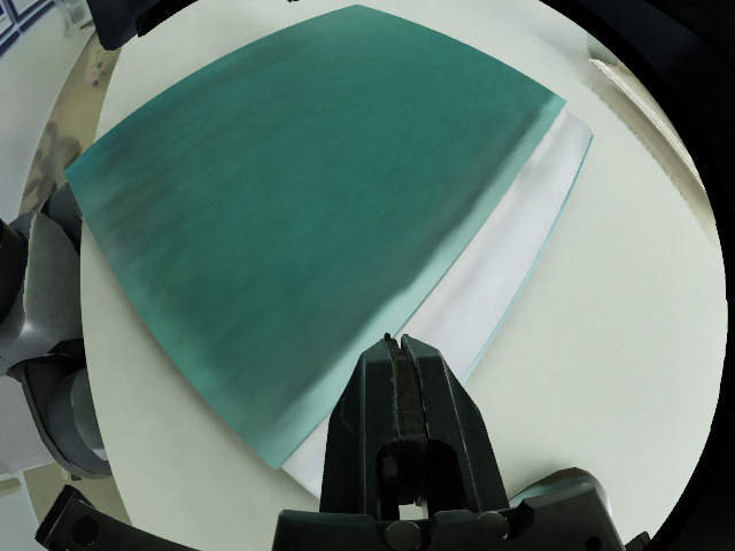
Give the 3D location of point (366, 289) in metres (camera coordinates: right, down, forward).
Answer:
(0.000, 0.006, 0.137)

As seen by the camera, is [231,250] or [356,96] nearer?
[231,250]

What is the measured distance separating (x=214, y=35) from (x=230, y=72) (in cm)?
16.5

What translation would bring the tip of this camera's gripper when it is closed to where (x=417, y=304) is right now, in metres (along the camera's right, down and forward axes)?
(0.012, -0.010, 0.029)

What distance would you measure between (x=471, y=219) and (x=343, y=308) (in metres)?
0.079

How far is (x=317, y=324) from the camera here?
0.425 feet

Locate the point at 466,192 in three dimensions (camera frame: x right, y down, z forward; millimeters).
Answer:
(53, -45, 164)

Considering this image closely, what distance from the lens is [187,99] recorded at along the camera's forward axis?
7.40 inches

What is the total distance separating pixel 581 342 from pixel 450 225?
104 mm

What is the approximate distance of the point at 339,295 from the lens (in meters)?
0.135

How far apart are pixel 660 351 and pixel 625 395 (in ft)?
0.175

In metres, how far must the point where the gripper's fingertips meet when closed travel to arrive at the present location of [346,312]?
0.032

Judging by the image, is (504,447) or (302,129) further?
(302,129)

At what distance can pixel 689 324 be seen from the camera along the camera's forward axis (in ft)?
0.544

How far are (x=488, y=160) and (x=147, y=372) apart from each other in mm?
223

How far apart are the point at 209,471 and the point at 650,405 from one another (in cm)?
25.6

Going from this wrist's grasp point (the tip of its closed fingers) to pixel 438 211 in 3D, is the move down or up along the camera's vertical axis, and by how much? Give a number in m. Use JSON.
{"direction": "up", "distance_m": 0.054}

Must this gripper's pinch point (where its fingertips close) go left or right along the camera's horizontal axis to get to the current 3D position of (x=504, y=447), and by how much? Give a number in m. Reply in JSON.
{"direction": "right", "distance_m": 0.057}

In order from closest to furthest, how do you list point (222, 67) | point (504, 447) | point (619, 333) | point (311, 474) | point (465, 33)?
point (311, 474) → point (504, 447) → point (619, 333) → point (222, 67) → point (465, 33)

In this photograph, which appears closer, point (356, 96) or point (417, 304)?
point (417, 304)

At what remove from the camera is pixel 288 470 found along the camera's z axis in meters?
0.111

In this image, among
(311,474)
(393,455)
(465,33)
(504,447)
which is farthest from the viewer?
(465,33)

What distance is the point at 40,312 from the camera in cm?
15.0

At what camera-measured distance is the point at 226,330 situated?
0.411ft

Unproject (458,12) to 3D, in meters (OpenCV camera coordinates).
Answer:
(0.131, -0.379, 0.345)

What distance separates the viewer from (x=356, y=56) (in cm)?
21.8

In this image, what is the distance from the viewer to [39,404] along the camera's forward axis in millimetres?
143
